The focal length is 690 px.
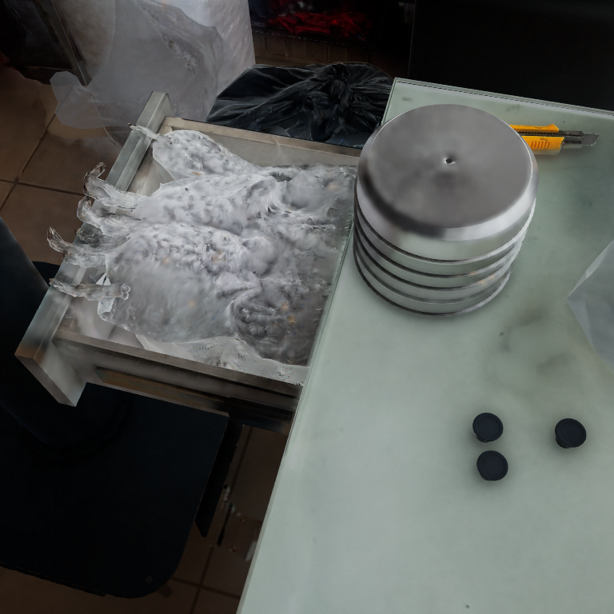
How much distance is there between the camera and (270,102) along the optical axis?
121.5 cm

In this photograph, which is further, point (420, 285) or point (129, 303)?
point (129, 303)

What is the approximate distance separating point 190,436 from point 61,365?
0.43 m

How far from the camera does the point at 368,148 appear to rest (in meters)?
0.58

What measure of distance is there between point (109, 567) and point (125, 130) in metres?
1.08

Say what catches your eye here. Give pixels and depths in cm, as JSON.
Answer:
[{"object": "black knob", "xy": [485, 422], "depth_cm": 57.0}, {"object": "yellow utility cutter", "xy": [532, 136], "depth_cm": 72.5}, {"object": "plain steel lid", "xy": [488, 182], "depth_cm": 55.8}]

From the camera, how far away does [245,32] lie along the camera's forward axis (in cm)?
163.3

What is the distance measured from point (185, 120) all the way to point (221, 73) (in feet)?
2.60

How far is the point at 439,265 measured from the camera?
0.57m

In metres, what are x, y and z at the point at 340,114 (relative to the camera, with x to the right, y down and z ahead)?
(0.059, -0.344, 1.233)

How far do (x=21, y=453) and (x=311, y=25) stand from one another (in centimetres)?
133.7

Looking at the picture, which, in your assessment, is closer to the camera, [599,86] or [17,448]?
[17,448]

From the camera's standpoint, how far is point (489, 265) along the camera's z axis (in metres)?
0.58

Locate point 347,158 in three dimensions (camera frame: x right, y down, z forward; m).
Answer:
(0.049, -0.181, 0.842)

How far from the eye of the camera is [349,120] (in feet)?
4.06

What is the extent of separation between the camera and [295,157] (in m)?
0.86

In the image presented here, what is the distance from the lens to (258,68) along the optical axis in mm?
1324

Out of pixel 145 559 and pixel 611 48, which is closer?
pixel 145 559
